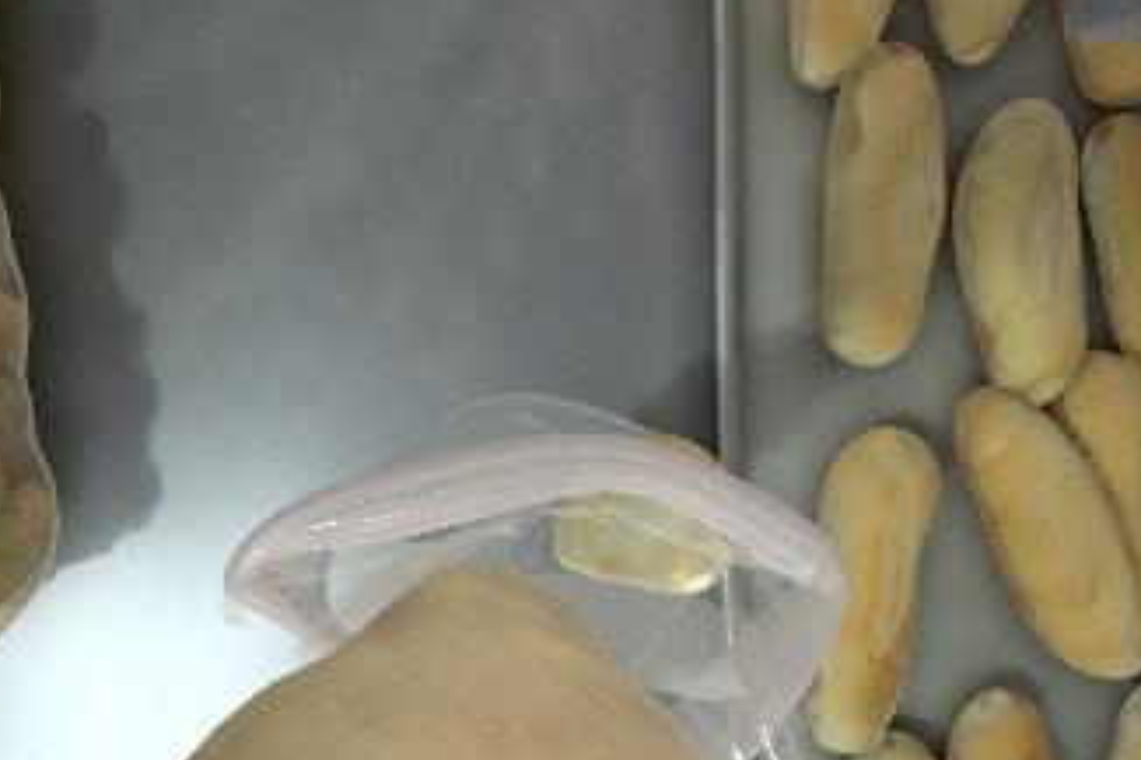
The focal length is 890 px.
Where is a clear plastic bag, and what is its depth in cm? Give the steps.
Pixel: (715, 656)
Endpoints: (315, 492), (825, 657)
Apparent span = √((825 - 315)² + (657 - 492)²) = 536 px
Physical span ≈ 14.6 cm
Distance = focal length · physical span / apparent span = 890 · 14.6 / 536 = 24.2 cm
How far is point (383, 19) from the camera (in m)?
0.450
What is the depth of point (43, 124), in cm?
44.2
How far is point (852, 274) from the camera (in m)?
0.414
